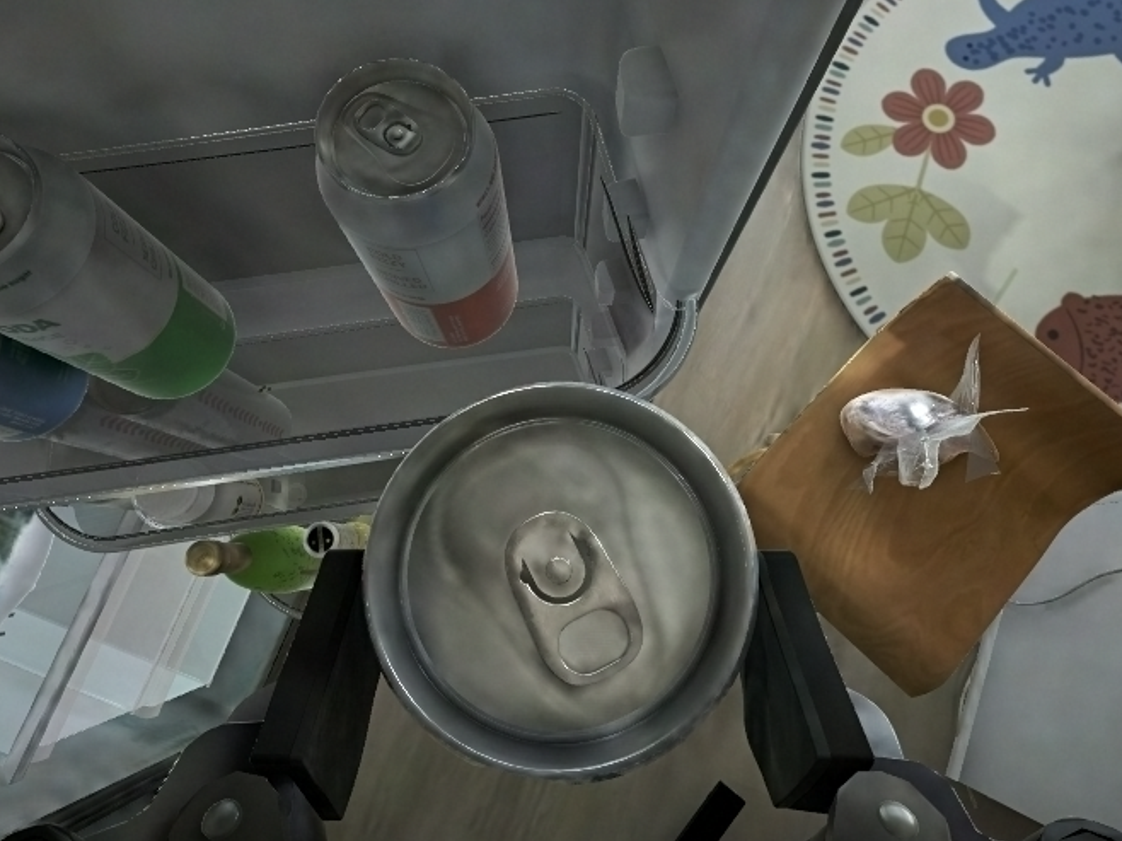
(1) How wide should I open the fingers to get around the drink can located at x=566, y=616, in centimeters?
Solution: 5.5 centimeters.
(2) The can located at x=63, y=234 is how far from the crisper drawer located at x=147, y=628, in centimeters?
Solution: 90.4 centimeters.
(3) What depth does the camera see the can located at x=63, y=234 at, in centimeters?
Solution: 21.0 centimeters.
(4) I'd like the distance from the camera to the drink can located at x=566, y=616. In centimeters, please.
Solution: 8.6 centimeters.
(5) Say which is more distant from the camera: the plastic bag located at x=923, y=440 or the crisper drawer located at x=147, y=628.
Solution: The crisper drawer.
